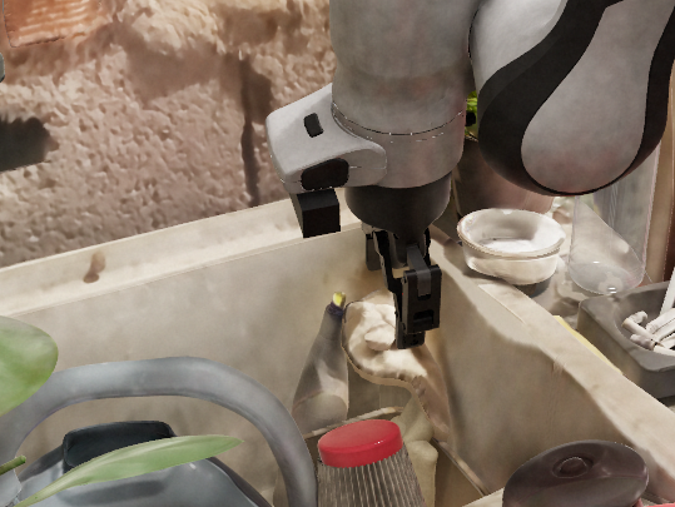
In this image, the depth of the white round tub at 522,248 is roughly 81 centimetres.
Point 567,473 and point 353,386 differ in depth, and the closer of them is point 567,473.
From the viewpoint of this photo, point 530,157 is 55 centimetres away.
The distance between the lens and point 262,282 is 86 centimetres.
The camera is separated from point 383,104 by 63 centimetres.
The z-distance from the camera to point 425,306 is 72 centimetres.
